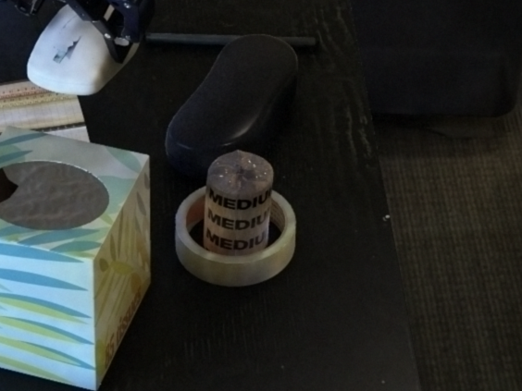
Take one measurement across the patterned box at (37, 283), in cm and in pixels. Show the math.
Real span ≈ 16.8 cm
Endpoints: (19, 371), (69, 138)
Apparent span = √((69 - 19)² + (371 - 138)²) = 238 px
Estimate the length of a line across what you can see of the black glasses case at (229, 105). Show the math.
Real span ≈ 7.4 cm
Endpoints: (200, 84), (271, 135)
Apparent span = √((271 - 200)² + (135 - 84)²) = 87 px
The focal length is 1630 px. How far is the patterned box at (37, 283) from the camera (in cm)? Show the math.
Depth = focal length · real span / apparent span = 1630 · 16.8 / 238 = 115.1 cm
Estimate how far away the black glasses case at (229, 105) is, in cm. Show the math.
Depth = focal length · real span / apparent span = 1630 · 7.4 / 87 = 138.6 cm
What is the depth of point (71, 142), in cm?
117.2
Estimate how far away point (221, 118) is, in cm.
133.5
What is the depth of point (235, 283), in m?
1.242
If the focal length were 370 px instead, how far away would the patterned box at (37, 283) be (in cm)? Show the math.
Depth = focal length · real span / apparent span = 370 · 16.8 / 238 = 26.1 cm
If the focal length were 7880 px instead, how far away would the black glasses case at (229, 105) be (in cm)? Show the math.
Depth = focal length · real span / apparent span = 7880 · 7.4 / 87 = 670.3 cm
